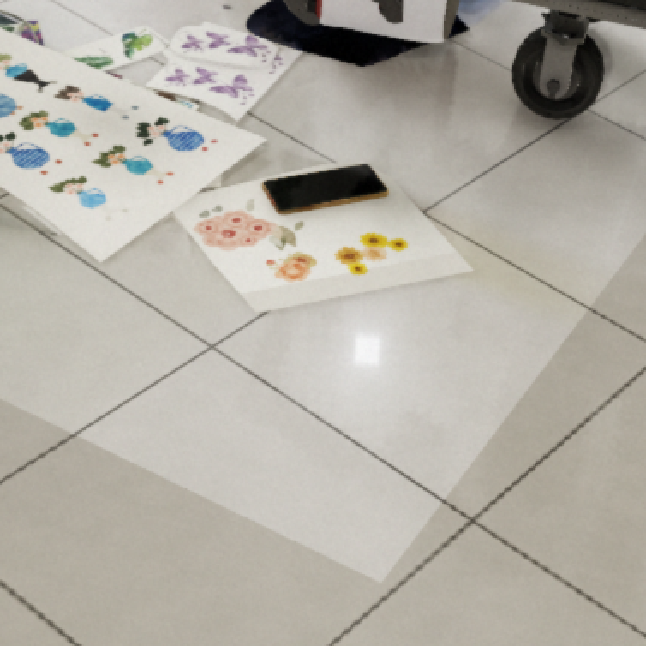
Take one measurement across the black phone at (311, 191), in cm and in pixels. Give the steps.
Real size: about 16.9 cm
Edge pixels: (268, 198), (381, 180)
Size in the image = sqrt((381 - 268)^2 + (198 - 180)^2) = 114 px
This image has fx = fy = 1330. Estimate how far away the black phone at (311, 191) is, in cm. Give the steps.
Distance from the camera = focal length * real size / size in the image = 1330 * 16.9 / 114 = 197.2 cm
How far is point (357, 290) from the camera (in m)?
1.752
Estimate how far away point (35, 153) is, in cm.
187.2
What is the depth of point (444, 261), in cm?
181.5
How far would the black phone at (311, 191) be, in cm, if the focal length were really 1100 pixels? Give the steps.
Distance from the camera = focal length * real size / size in the image = 1100 * 16.9 / 114 = 163.1 cm
